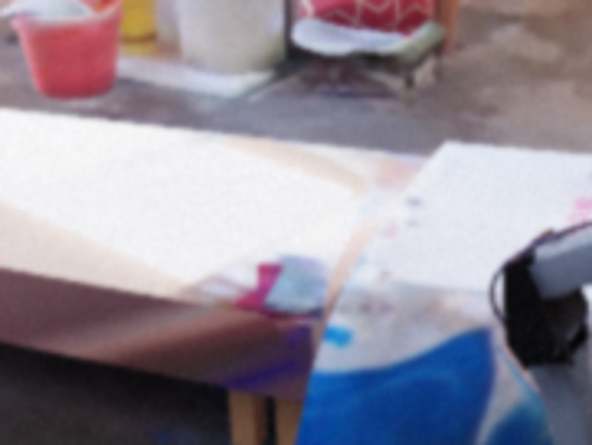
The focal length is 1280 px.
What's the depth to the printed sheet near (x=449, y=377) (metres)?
1.61
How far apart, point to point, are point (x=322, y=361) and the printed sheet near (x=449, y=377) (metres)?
0.16
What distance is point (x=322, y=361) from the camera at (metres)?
1.62
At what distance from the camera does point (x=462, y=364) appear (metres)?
1.61
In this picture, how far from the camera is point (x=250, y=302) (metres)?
1.72
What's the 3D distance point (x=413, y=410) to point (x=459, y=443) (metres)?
0.07
